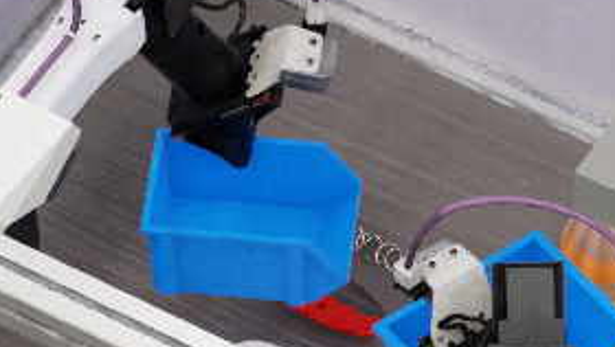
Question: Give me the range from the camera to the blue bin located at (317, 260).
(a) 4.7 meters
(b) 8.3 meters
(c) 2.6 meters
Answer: (a)

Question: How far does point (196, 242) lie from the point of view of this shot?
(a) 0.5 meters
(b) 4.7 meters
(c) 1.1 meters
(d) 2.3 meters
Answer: (b)

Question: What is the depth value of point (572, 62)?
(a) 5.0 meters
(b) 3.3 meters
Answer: (a)

